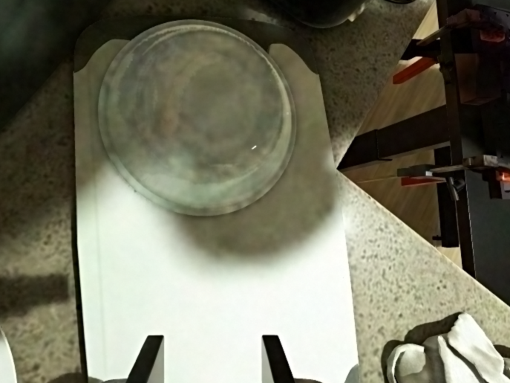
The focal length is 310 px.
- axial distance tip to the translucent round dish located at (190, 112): 100mm
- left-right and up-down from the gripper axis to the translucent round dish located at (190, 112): left by 19mm and up by 125mm
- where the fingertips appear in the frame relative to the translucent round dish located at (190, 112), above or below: below
